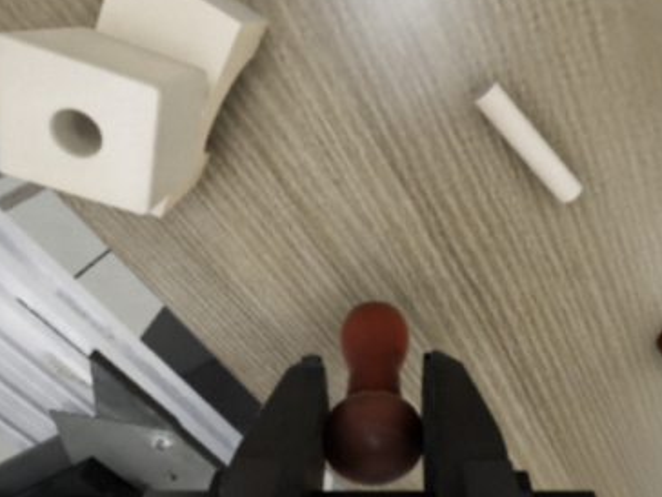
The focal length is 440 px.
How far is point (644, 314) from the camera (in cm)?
18.5
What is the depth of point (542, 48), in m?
0.138
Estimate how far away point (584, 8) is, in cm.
13.3
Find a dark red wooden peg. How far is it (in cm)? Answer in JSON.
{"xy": [361, 426], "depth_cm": 11.0}
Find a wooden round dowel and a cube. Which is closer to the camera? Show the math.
Wooden round dowel: at (542, 159), depth ~ 14.5 cm
Cube: at (150, 104), depth ~ 8.6 cm
Comparison: 8.6 < 14.5
Closer: cube
